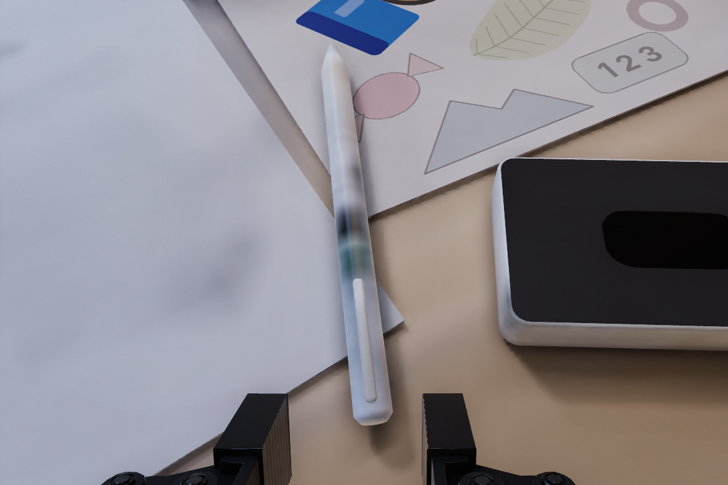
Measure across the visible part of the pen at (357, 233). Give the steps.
Physical size ≈ 1.0 cm
Endpoints: (336, 235), (369, 232)
Size in pixels = √((369 − 336)² + (235 − 232)²) = 33 px
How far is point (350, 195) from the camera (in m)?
0.170
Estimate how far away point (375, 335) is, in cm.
14.8
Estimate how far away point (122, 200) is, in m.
0.183
